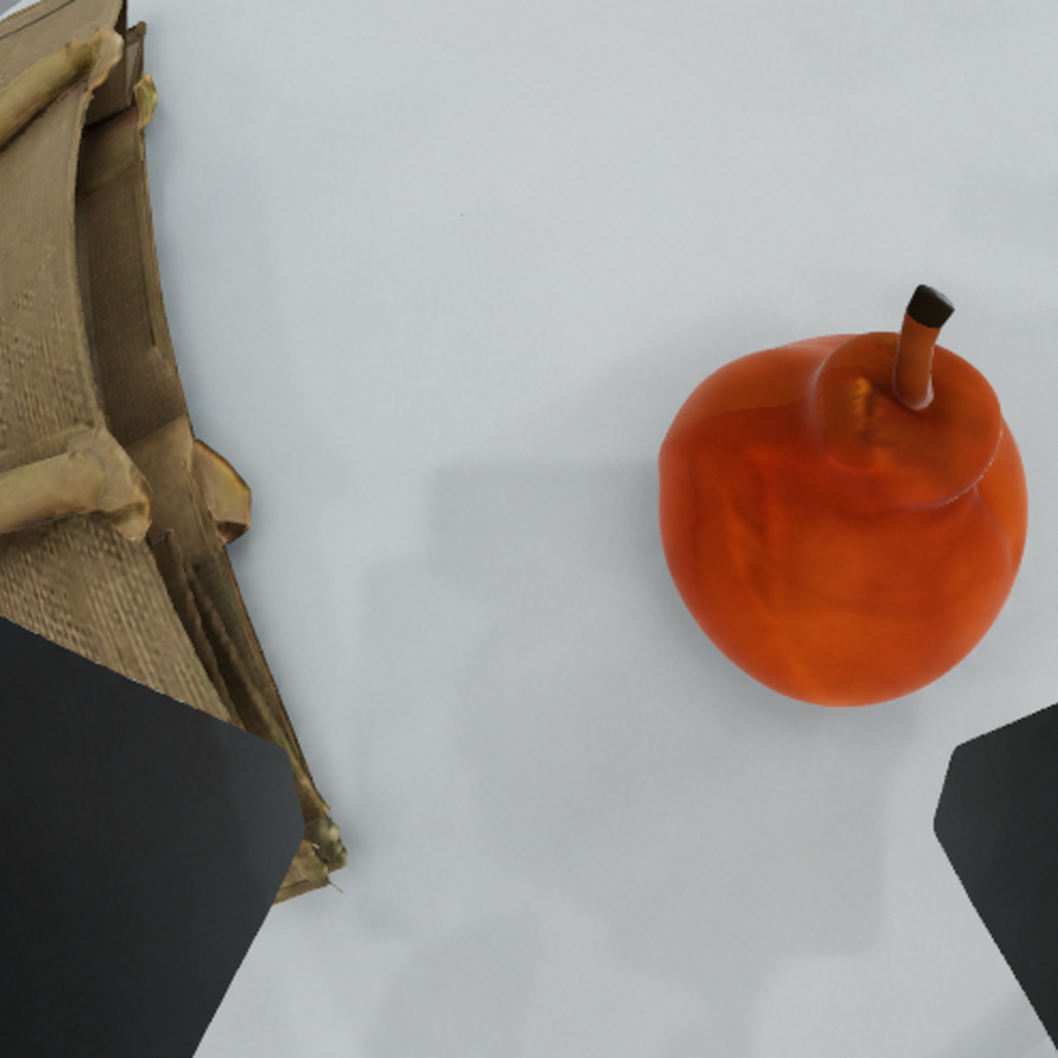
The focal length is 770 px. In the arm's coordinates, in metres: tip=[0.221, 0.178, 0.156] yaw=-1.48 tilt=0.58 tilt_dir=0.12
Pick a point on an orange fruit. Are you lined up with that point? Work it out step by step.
Orange fruit: at (842, 579)
Going straight down, the gripper lands at: (617, 770)
Error right in the image ≈ 0.038 m
Error up in the image ≈ 0.034 m
Image right, in the arm's axes = (cos(yaw), sin(yaw)) = (cos(-1.48), sin(-1.48)) = (0.091, -0.996)
Image up, in the arm's axes = (-sin(yaw), cos(yaw)) = (0.996, 0.091)
Move = error right · image right + error up · image up = 0.038 · (0.091, -0.996) + 0.034 · (0.996, 0.091) = (0.037, -0.035) m
New position = tip + move = (0.221, 0.178) + (0.037, -0.035) = (0.258, 0.143) m
Distance to move = √(0.037² + (-0.035)²) = 0.051 m
Lined up (within 0.02 m)? 0.051 ≥ 0.02, so no
